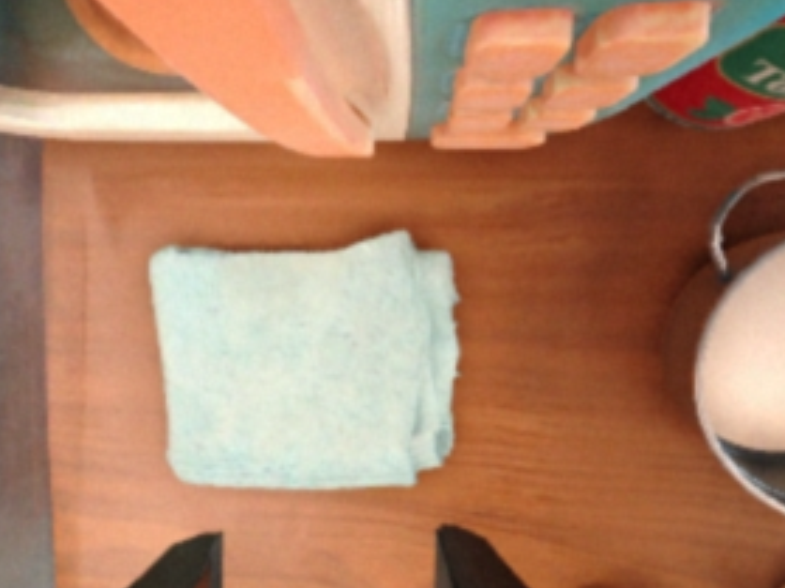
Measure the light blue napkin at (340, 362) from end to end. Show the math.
Physical size ≈ 12.1 cm
Opposite edges: (163, 373), (458, 355)
Size in the image = √((458 − 163)² + (373 − 355)²) = 296 px
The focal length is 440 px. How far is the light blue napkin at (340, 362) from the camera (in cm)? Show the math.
Distance = focal length × physical size ÷ size in the image = 440 × 12.1 ÷ 296 = 18.0 cm
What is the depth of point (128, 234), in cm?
18.8
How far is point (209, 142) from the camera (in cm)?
18.1
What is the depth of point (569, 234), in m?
0.17
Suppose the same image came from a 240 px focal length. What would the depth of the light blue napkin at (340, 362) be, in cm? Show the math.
Distance = focal length × physical size ÷ size in the image = 240 × 12.1 ÷ 296 = 9.8 cm
